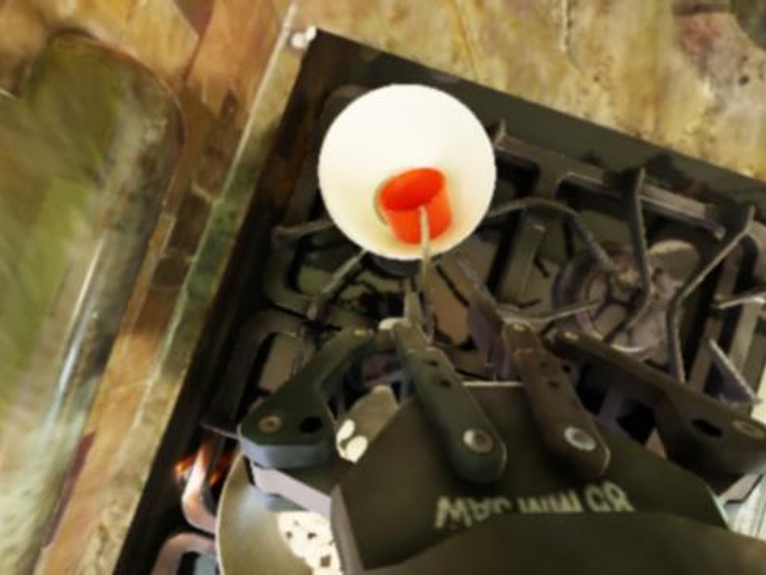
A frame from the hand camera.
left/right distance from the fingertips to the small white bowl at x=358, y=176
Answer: Left by 53 mm
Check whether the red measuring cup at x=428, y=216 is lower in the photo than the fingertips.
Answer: No
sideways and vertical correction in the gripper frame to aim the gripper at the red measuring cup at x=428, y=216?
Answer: Left by 1 mm / up by 39 mm
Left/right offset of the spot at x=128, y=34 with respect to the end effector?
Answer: Left by 189 mm
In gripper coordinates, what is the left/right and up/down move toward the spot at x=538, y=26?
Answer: Right by 133 mm / up by 209 mm
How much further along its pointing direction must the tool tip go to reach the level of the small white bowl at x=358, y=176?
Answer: 107 mm
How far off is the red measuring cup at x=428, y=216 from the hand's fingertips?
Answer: 75 mm
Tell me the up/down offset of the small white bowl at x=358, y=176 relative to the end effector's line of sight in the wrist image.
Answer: Up by 63 mm
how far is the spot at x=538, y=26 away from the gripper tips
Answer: 362 mm
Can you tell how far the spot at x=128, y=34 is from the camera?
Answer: 189 mm
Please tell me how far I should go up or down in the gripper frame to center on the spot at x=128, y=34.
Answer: Up by 146 mm
